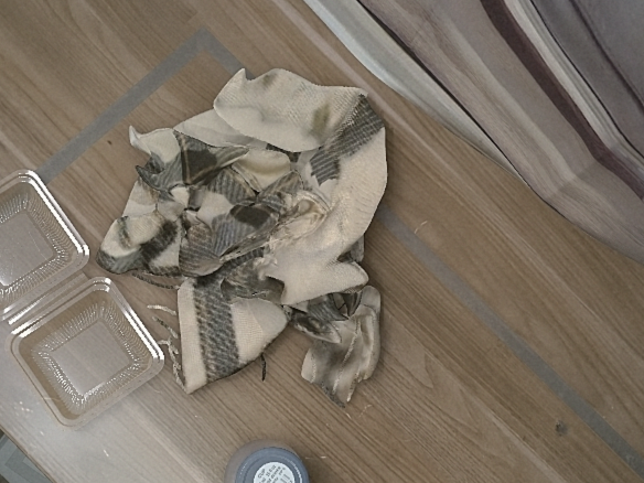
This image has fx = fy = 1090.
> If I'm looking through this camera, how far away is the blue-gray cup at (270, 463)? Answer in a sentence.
The camera is 1.05 meters from the blue-gray cup at (270, 463).
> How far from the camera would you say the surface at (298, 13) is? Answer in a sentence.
The surface at (298, 13) sits about 1.30 meters away.
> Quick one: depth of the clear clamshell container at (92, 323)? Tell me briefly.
Estimated at 1.21 meters.
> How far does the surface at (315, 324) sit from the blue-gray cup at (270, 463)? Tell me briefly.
0.20 meters
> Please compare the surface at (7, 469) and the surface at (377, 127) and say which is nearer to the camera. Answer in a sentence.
The surface at (377, 127) is closest.
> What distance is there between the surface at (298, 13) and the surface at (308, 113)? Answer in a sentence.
My estimate is 0.15 meters.
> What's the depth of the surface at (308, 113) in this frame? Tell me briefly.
Somewhere near 1.22 meters.
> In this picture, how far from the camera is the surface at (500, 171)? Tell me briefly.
1.29 meters or so.
